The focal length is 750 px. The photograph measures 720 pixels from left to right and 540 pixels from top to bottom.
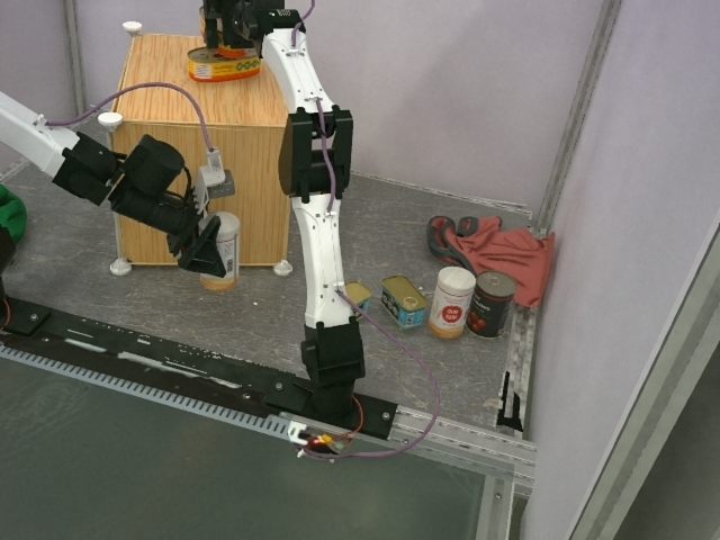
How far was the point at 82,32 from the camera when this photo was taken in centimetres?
182.7

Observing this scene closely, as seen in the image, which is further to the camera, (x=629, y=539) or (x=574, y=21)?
(x=574, y=21)

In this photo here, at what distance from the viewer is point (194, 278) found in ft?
4.616

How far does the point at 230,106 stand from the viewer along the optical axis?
52.49 inches

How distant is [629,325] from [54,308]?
0.967 meters

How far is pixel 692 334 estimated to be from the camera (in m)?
0.644

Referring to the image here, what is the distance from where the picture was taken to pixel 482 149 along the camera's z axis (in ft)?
5.684

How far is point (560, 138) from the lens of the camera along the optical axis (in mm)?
1671

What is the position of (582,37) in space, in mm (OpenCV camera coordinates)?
(458, -479, 1540)

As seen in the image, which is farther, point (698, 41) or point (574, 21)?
point (574, 21)

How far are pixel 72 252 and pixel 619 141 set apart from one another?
3.277 feet

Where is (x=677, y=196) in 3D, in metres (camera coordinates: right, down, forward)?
(0.294, -0.068, 0.691)

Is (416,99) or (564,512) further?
(416,99)

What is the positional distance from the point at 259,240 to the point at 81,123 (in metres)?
0.754

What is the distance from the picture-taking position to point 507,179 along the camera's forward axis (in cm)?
175.9

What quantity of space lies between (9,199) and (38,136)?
17.79 inches

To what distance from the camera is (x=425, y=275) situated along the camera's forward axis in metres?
1.501
